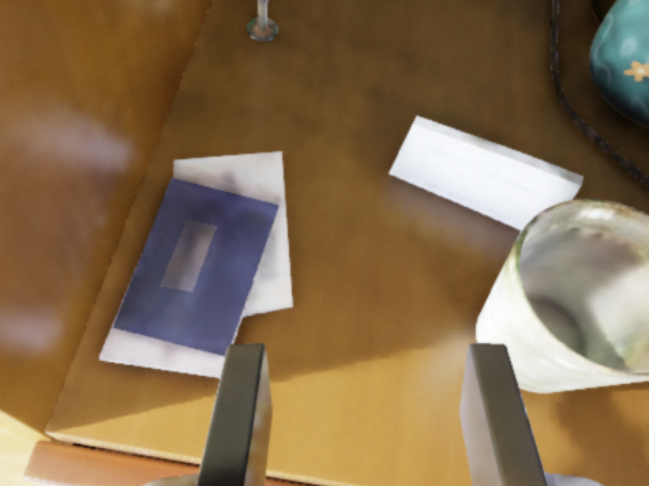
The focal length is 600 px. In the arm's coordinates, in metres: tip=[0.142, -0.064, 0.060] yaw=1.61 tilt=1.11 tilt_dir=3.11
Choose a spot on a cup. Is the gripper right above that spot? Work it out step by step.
Cup: pixel (640, 304)
Going straight down, the gripper lands at: (306, 462)
Offset right in the picture ≈ 0.137 m
Offset up in the picture ≈ 0.059 m
Picture right, in the arm's axes = (cos(yaw), sin(yaw)) = (cos(1.61), sin(1.61)) = (-0.039, 0.999)
Picture up, in the arm's axes = (-sin(yaw), cos(yaw)) = (-0.999, -0.039)
Move = offset right * picture right + offset up * picture up = 0.137 * (-0.039, 0.999) + 0.059 * (-0.999, -0.039) = (-0.064, 0.135) m
Goal = tip + move = (0.142, -0.064) + (-0.064, 0.135) = (0.078, 0.071) m
Length of the move = sqrt((-0.064)^2 + 0.135^2) = 0.149 m
Lined up (within 0.02 m)? 0.149 >= 0.02, so no
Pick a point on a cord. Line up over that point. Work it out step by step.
Cord: pixel (554, 27)
Going straight down, the gripper lands at: (306, 462)
Offset right in the picture ≈ 0.157 m
Offset up in the picture ≈ 0.267 m
Picture right, in the arm's axes = (cos(yaw), sin(yaw)) = (cos(1.61), sin(1.61)) = (-0.039, 0.999)
Picture up, in the arm's axes = (-sin(yaw), cos(yaw)) = (-0.999, -0.039)
Move = offset right * picture right + offset up * picture up = 0.157 * (-0.039, 0.999) + 0.267 * (-0.999, -0.039) = (-0.273, 0.146) m
Goal = tip + move = (0.142, -0.064) + (-0.273, 0.146) = (-0.131, 0.082) m
Length of the move = sqrt((-0.273)^2 + 0.146^2) = 0.310 m
Lined up before the move (within 0.02 m)? 0.310 >= 0.02, so no
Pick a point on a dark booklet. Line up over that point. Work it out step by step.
Dark booklet: pixel (183, 317)
Going straight down, the gripper lands at: (306, 462)
Offset right in the picture ≈ -0.056 m
Offset up in the picture ≈ 0.057 m
Picture right, in the arm's axes = (cos(yaw), sin(yaw)) = (cos(1.61), sin(1.61)) = (-0.039, 0.999)
Picture up, in the arm's axes = (-sin(yaw), cos(yaw)) = (-0.999, -0.039)
Move = offset right * picture right + offset up * picture up = -0.056 * (-0.039, 0.999) + 0.057 * (-0.999, -0.039) = (-0.055, -0.058) m
Goal = tip + move = (0.142, -0.064) + (-0.055, -0.058) = (0.087, -0.122) m
Length of the move = sqrt((-0.055)^2 + (-0.058)^2) = 0.080 m
Lined up before the move (within 0.02 m)? 0.080 >= 0.02, so no
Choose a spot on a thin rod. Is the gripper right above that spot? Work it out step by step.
Thin rod: pixel (269, 30)
Going straight down, the gripper lands at: (306, 462)
Offset right in the picture ≈ -0.030 m
Offset up in the picture ≈ 0.240 m
Picture right, in the arm's axes = (cos(yaw), sin(yaw)) = (cos(1.61), sin(1.61)) = (-0.039, 0.999)
Picture up, in the arm's axes = (-sin(yaw), cos(yaw)) = (-0.999, -0.039)
Move = offset right * picture right + offset up * picture up = -0.030 * (-0.039, 0.999) + 0.240 * (-0.999, -0.039) = (-0.239, -0.039) m
Goal = tip + move = (0.142, -0.064) + (-0.239, -0.039) = (-0.097, -0.103) m
Length of the move = sqrt((-0.239)^2 + (-0.039)^2) = 0.242 m
Lined up (within 0.02 m)? 0.242 >= 0.02, so no
